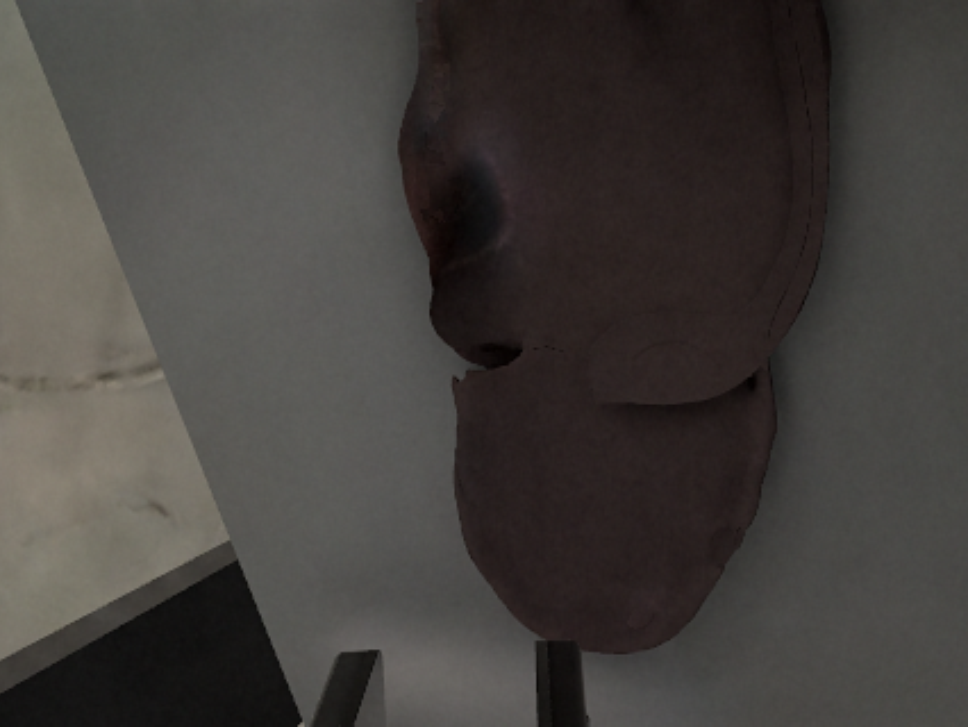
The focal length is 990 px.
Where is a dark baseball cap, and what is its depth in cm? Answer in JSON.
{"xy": [644, 180], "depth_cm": 32.4}
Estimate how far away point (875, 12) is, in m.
0.320
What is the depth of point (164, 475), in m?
1.329
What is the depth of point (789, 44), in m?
0.315
